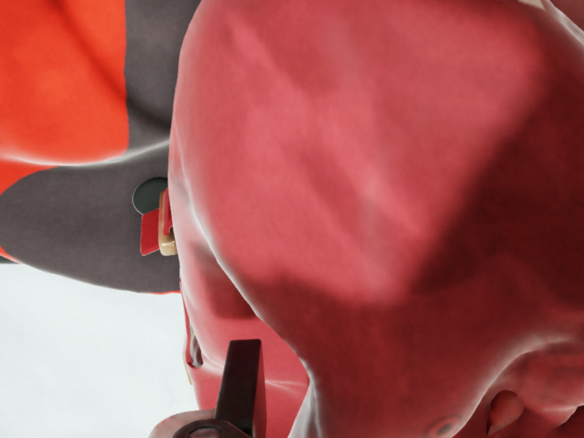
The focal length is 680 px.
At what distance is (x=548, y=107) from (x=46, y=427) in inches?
11.03

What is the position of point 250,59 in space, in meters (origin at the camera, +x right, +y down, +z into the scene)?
(-0.007, -0.029, 0.122)

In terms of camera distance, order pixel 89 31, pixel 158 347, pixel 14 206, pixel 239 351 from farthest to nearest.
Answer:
pixel 158 347
pixel 14 206
pixel 89 31
pixel 239 351

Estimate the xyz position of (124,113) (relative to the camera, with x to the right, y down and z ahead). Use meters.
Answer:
(-0.043, -0.027, 0.175)

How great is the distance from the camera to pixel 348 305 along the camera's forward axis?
0.122m

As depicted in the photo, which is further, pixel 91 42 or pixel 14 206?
pixel 14 206

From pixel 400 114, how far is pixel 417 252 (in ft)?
0.079

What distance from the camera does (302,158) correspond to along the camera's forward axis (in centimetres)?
12.1

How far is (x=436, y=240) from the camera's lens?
11.7 centimetres

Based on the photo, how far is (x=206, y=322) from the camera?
19.5cm

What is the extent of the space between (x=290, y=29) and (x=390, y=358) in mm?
61

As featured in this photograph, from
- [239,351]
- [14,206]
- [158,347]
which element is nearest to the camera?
[239,351]

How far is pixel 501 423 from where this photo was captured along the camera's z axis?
0.544 feet

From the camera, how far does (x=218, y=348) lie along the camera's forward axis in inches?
7.85

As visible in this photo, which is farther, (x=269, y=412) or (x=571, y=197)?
(x=269, y=412)

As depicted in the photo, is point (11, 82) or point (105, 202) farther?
point (105, 202)

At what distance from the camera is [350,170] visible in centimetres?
11.5

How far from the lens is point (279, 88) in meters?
0.119

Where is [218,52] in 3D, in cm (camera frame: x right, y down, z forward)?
(-1.4, -3.1, 12.8)

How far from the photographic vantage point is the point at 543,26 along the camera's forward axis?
4.59 inches

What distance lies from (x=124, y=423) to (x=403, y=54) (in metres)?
0.250

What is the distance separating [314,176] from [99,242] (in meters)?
0.127
